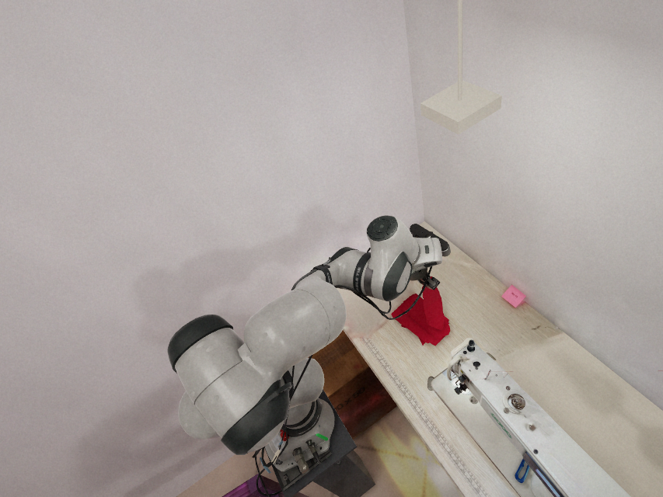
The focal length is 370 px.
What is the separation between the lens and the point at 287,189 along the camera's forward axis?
1.12 meters

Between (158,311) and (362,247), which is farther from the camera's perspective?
(362,247)

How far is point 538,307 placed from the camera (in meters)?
1.18

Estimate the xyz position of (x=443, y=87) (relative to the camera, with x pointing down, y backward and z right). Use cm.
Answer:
(-43.7, -100.2, 30.5)

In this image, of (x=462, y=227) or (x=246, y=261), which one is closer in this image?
(x=246, y=261)

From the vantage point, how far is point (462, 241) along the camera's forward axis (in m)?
1.38

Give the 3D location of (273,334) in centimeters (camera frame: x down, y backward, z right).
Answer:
(12.2, -53.0, -8.2)

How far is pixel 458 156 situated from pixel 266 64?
0.61 metres

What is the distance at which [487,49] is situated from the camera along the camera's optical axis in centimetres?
80.8

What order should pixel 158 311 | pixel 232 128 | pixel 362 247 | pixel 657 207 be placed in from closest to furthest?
pixel 657 207 < pixel 232 128 < pixel 158 311 < pixel 362 247

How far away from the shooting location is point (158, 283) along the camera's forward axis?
108.7cm

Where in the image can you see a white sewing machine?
(570, 467)

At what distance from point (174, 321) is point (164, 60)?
765 millimetres

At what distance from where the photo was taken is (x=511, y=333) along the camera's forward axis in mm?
1172

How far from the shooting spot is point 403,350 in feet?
4.03

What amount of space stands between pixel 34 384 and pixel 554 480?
4.397 feet

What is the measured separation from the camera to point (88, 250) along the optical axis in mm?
929

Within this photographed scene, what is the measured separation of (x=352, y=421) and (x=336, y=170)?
114.9cm
